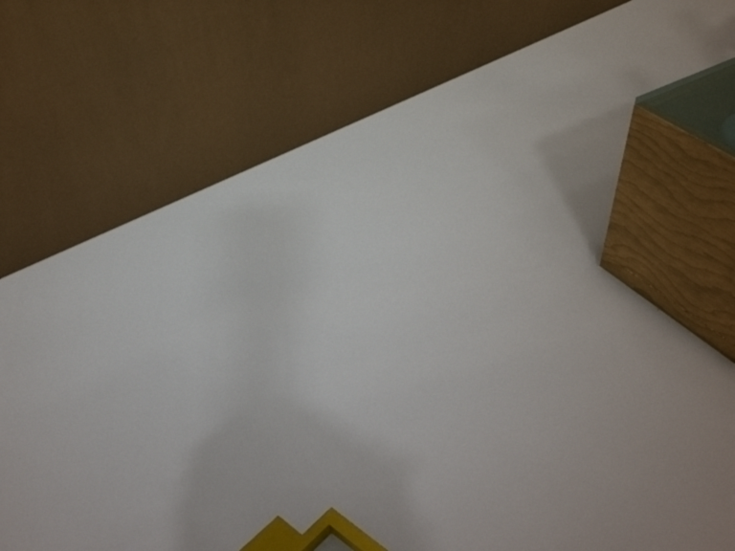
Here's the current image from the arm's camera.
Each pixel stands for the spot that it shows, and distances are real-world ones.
For the log: distance between point x=16, y=71 and point x=80, y=133?

4.9 cm.

Is point x=408, y=414 or is point x=80, y=133 the farther one from the camera?

Point x=80, y=133.

From where this photo was taken, how far away is point x=697, y=288?

39.7 cm.

What's the distance to point x=16, y=71 from the camera position?

40.4 cm.

